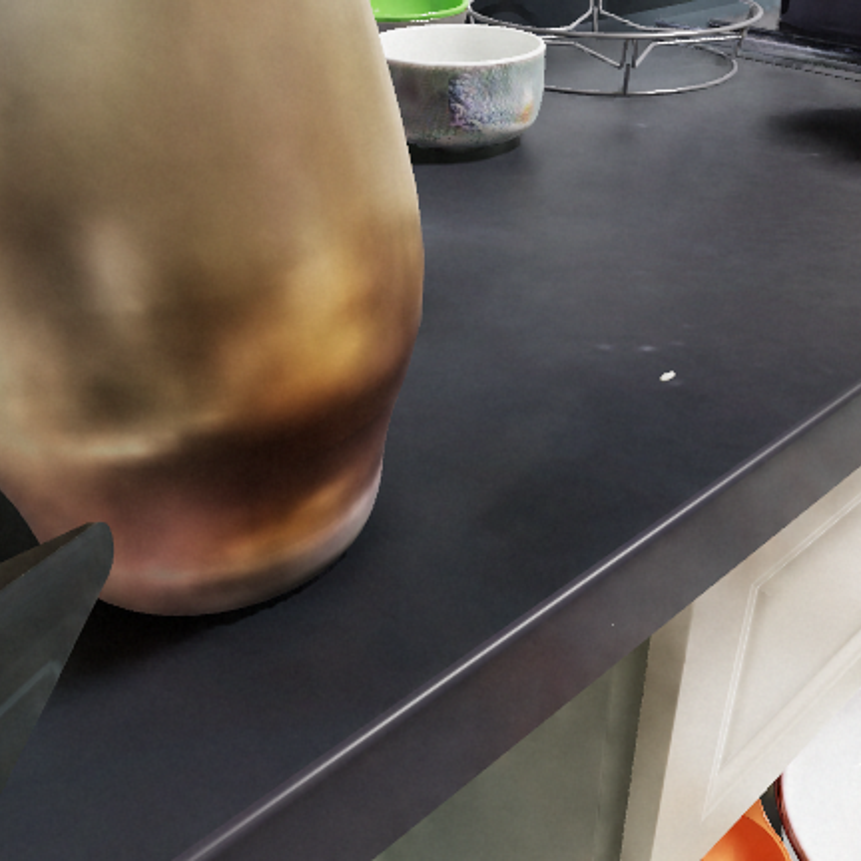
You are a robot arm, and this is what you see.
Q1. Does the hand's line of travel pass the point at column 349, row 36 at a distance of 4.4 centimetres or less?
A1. No.

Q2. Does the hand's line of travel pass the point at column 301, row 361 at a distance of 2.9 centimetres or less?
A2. No.

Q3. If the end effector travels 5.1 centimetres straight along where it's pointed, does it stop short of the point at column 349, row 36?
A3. Yes.

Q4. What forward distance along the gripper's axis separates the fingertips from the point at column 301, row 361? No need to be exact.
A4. 7 centimetres.

